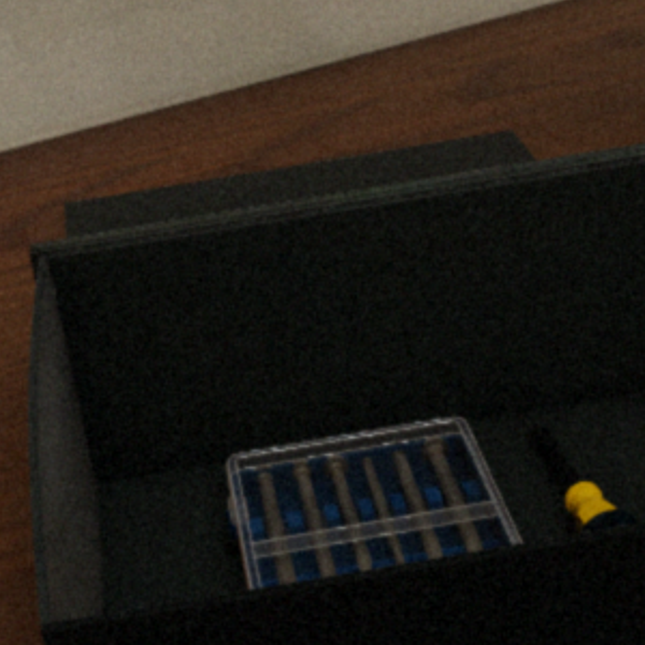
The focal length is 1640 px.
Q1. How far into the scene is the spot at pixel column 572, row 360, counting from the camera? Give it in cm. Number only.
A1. 50.4

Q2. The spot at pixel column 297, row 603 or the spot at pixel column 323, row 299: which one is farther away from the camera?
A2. spot at pixel column 323, row 299

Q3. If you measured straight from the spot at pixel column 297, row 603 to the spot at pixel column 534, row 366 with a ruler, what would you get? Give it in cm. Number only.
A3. 20.7

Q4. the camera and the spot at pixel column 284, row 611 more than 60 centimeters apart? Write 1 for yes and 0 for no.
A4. 0

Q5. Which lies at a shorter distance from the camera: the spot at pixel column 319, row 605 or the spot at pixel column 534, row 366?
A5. spot at pixel column 319, row 605

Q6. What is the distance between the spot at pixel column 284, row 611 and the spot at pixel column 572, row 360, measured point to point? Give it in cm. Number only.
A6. 21.4

